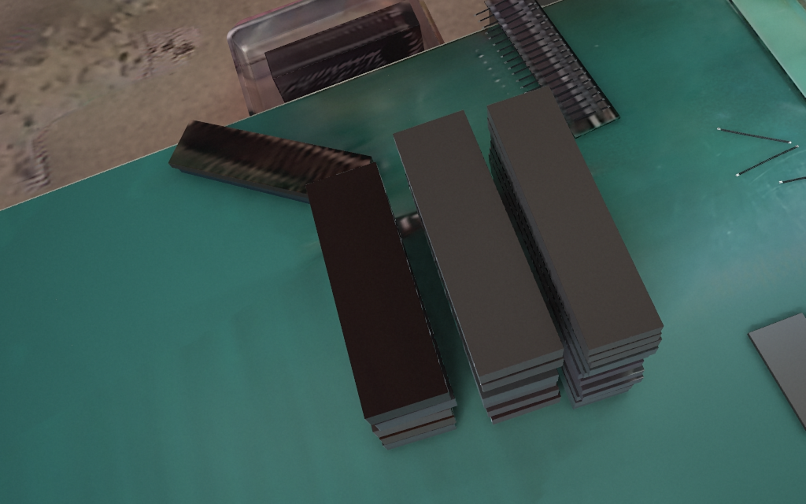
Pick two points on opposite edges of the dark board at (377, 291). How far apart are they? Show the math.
Physical span ≈ 8.1 cm
Opposite edges: (335, 305), (413, 280)
Span in the image = sqrt((413 - 335)^2 + (305 - 280)^2) = 82 px
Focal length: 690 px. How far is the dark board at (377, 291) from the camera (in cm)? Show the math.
Distance = focal length * physical span / span in the image = 690 * 8.1 / 82 = 68.2 cm
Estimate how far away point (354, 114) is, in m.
0.964
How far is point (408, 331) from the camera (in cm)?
66.0
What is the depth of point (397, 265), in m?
0.690
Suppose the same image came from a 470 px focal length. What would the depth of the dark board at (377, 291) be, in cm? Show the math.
Distance = focal length * physical span / span in the image = 470 * 8.1 / 82 = 46.4 cm
